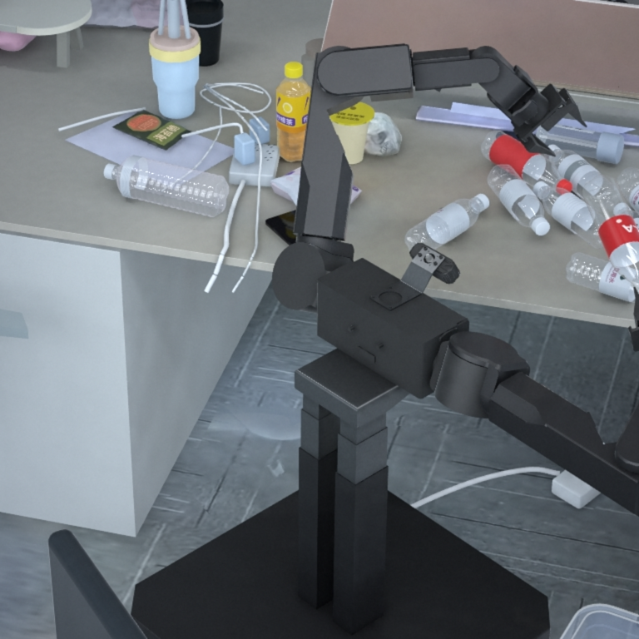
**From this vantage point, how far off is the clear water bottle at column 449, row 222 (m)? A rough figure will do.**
4.0 m

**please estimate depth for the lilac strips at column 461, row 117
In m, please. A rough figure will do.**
4.4 m

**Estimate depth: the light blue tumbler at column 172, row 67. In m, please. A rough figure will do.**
4.3 m

